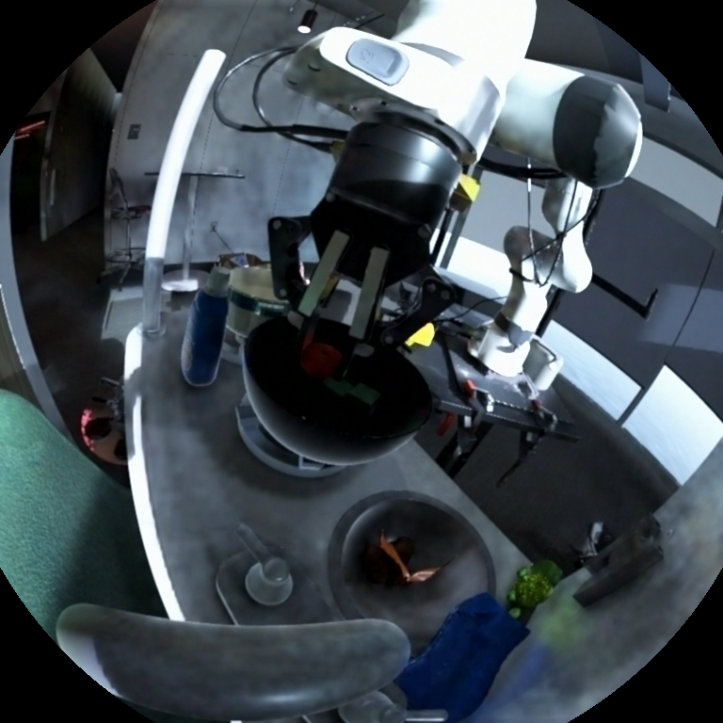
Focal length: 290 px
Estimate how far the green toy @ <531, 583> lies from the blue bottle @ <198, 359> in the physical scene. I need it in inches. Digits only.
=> 15.0
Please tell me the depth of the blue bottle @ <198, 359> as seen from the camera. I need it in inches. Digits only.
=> 9.8
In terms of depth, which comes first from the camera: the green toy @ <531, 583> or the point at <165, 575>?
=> point at <165, 575>
